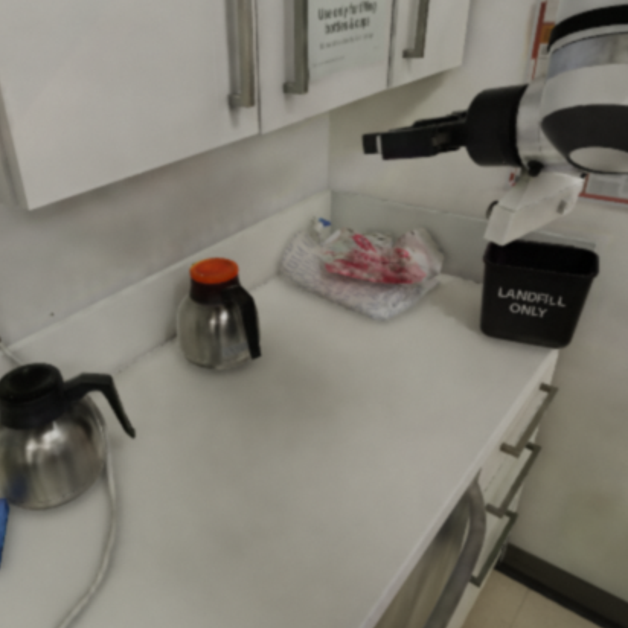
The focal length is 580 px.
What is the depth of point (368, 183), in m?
1.449
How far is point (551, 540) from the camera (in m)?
1.513
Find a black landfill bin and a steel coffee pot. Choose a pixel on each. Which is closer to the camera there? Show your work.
Black landfill bin: at (538, 308), depth ≈ 107.1 cm
Steel coffee pot: at (26, 465), depth ≈ 79.0 cm
Comparison: 79.0 < 107.1
Closer: steel coffee pot
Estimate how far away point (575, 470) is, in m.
1.389
